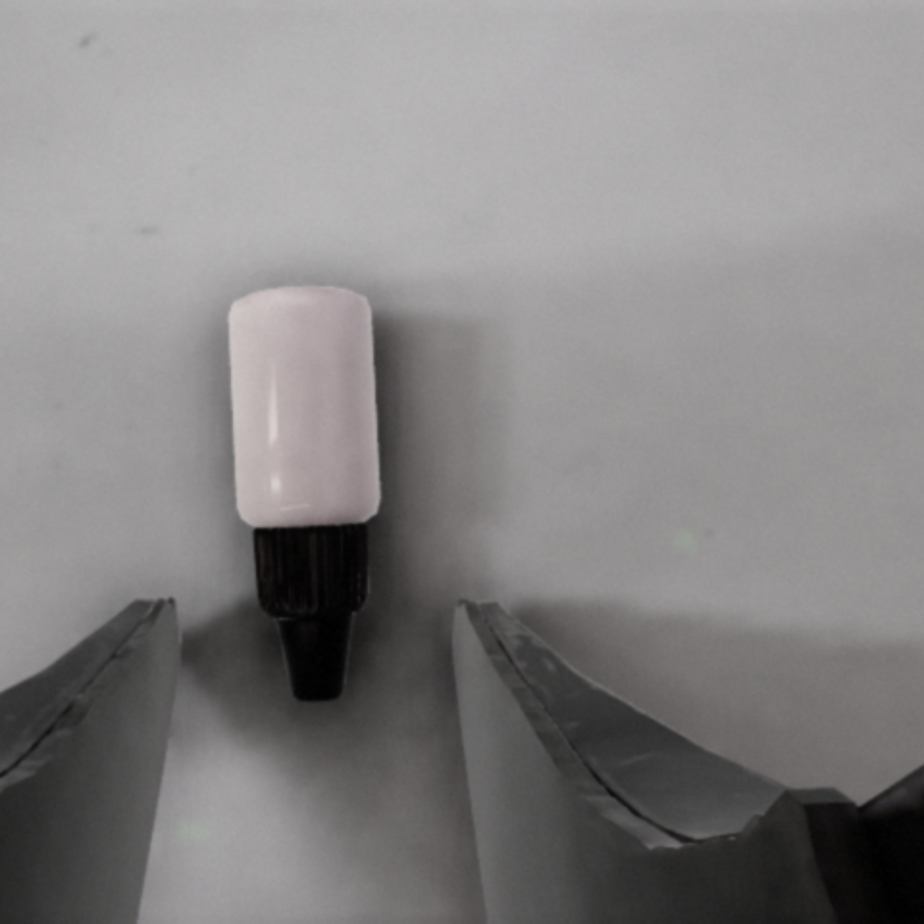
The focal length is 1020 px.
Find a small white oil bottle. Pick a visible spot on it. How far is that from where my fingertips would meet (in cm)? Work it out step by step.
Where the fingertips would meet: pixel (311, 585), depth ≈ 14.1 cm
Small white oil bottle: pixel (328, 434), depth ≈ 13.4 cm
Forward = object depth - fingertip depth = 13.4 - 14.1 = -0.7 cm
Right of the fingertips ≈ 0.3 cm
Down from the fingertips ≈ -2.1 cm
Straight-line distance = √(forward² + right² + down²) = √((-0.7)² + 0.3² + (-2.1)²) = 2.2 cm
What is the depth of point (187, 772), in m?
0.15
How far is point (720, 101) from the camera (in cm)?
15.5
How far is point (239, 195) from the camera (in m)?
0.15
